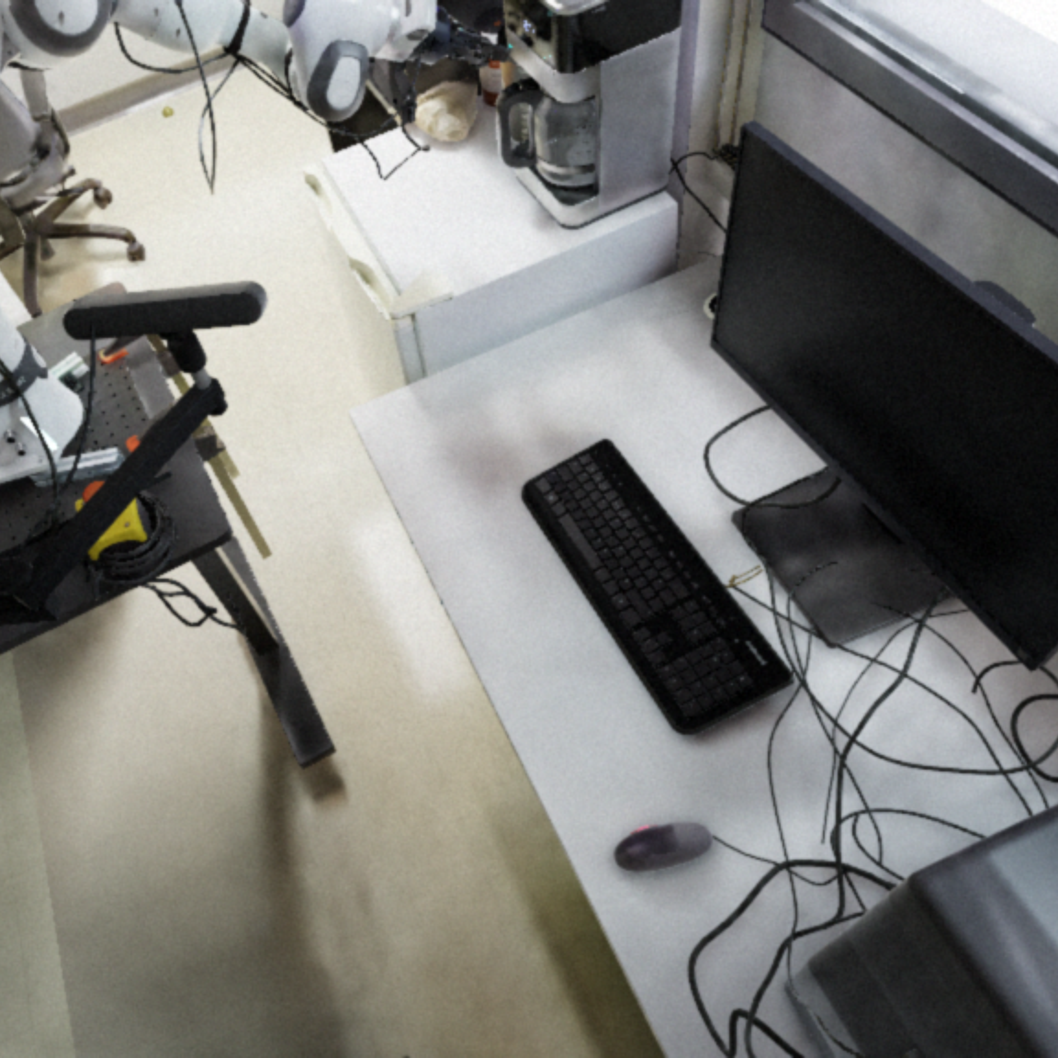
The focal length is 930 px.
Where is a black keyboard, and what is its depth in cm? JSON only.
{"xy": [689, 649], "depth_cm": 121.1}
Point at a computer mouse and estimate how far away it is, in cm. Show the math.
Location: (682, 847)
Endpoints: (613, 855), (712, 838)
Apparent size = √((712 - 613)² + (855 - 838)²) = 100 px
Physical size ≈ 11.5 cm
Depth = focal length × physical size / apparent size = 930 × 11.5 / 100 = 107.0 cm
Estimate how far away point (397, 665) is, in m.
2.07
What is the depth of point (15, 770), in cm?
210.3
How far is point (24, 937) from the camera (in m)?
1.89
